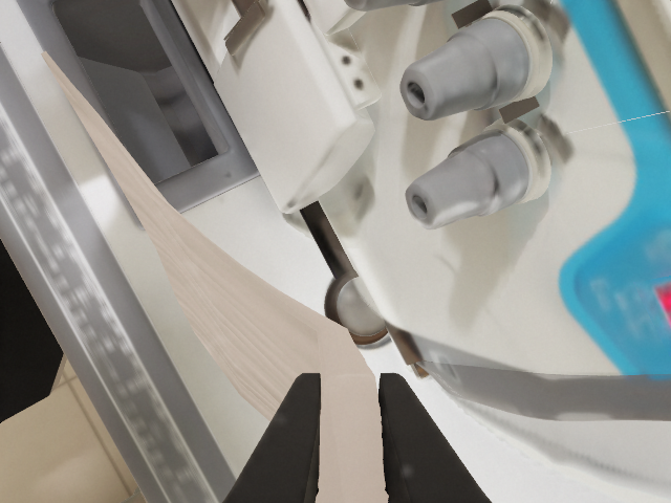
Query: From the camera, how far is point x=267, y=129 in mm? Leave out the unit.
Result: 310
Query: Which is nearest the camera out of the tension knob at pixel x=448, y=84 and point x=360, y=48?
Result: tension knob at pixel x=448, y=84
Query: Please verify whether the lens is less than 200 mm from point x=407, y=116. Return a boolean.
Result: false
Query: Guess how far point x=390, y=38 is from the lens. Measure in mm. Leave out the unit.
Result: 247
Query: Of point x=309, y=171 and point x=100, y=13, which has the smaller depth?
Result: point x=309, y=171
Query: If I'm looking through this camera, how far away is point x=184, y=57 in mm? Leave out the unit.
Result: 357
